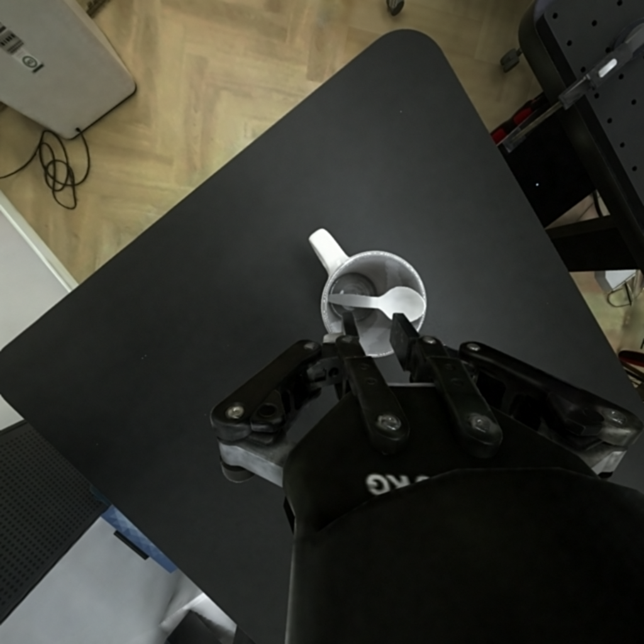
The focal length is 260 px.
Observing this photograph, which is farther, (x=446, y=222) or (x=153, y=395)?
(x=153, y=395)

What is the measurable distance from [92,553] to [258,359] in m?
0.751

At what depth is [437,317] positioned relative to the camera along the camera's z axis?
338mm

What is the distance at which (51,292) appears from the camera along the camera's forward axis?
0.936m

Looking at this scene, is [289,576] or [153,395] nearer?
[153,395]

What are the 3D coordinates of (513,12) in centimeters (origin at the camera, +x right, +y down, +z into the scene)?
(70.1, -113.1, 94.0)

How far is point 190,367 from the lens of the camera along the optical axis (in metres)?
0.339

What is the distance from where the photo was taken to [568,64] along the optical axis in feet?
0.880

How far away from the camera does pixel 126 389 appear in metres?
0.341

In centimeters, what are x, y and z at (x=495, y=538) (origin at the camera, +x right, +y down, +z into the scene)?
(2.1, 2.6, 3.1)

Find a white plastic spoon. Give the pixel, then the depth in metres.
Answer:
(410, 306), 0.221 metres

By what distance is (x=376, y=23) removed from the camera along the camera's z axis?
0.933m

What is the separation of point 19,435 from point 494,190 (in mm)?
1101

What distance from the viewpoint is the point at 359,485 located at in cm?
6.2

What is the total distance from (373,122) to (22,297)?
1.177 meters

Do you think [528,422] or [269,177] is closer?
[528,422]

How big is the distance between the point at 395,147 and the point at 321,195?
0.341 ft

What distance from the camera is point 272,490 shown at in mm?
370
